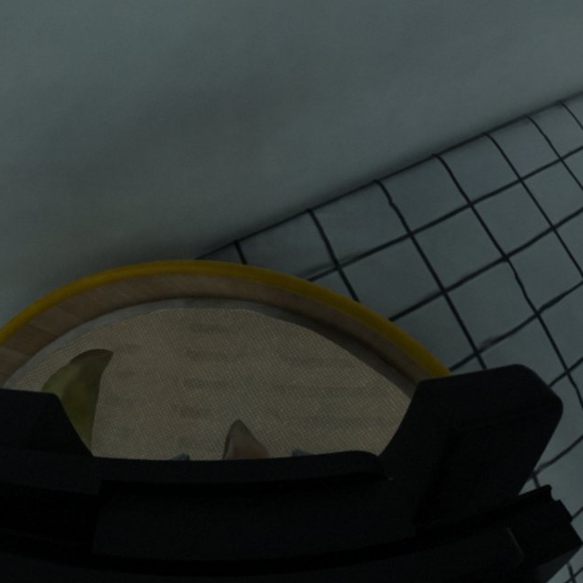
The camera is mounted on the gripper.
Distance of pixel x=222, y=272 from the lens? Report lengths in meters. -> 0.149 m
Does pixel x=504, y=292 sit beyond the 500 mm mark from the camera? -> No
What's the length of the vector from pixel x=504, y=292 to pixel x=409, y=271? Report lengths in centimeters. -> 5.9 cm
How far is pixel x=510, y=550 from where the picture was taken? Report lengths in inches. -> 1.1 in
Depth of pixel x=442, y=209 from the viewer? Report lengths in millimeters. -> 235 mm
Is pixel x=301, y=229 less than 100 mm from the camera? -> No
